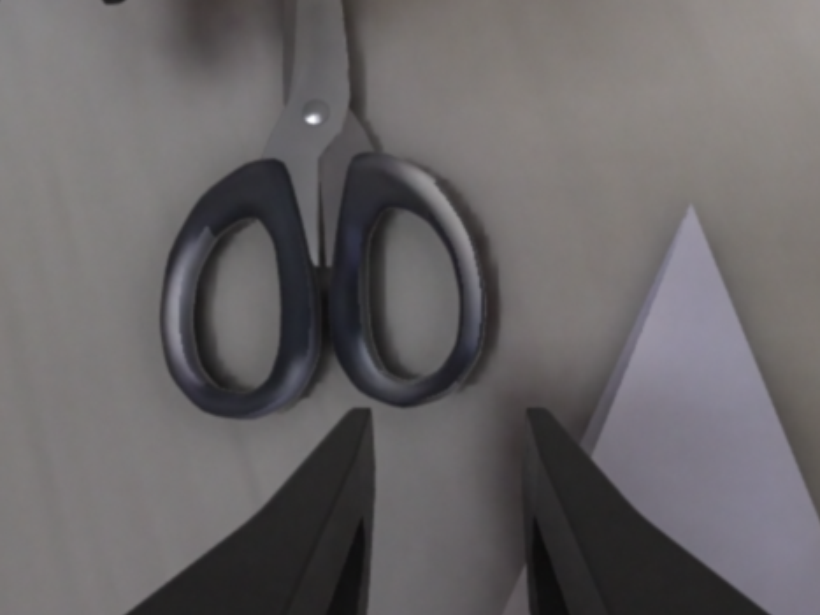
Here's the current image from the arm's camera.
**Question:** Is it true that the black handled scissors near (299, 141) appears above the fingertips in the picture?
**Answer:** yes

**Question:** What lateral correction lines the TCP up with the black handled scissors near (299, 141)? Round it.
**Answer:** left: 3 cm

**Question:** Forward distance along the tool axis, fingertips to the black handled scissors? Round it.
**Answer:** approximately 7 cm

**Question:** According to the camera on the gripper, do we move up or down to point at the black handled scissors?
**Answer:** up

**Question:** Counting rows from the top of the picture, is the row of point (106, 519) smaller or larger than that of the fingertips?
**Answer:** larger

